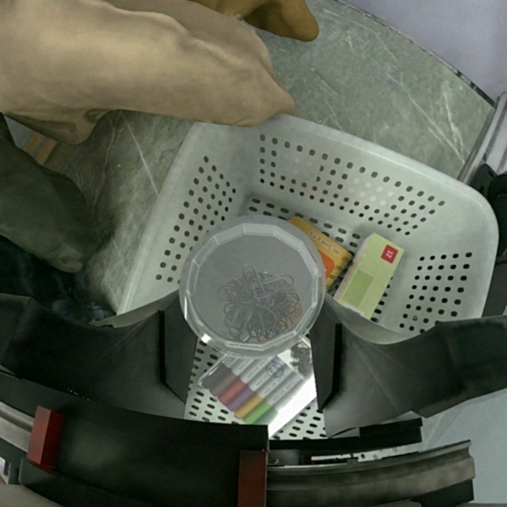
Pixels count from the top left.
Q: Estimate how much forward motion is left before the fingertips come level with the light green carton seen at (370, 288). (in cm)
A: 5.2
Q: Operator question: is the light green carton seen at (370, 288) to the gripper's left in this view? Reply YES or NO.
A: NO
